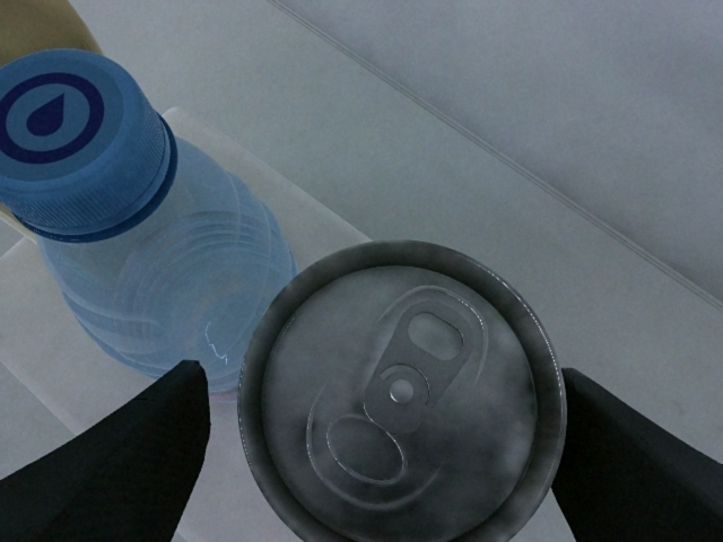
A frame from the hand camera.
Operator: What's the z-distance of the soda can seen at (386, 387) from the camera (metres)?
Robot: Roughly 0.086 metres
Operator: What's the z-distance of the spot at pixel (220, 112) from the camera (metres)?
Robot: Roughly 0.449 metres
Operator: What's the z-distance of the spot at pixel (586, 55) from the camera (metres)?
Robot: Roughly 0.314 metres
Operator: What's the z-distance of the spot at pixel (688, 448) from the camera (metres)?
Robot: Roughly 0.081 metres
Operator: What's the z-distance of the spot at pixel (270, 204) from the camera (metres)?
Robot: Roughly 0.258 metres
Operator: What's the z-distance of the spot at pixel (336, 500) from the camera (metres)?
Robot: Roughly 0.081 metres
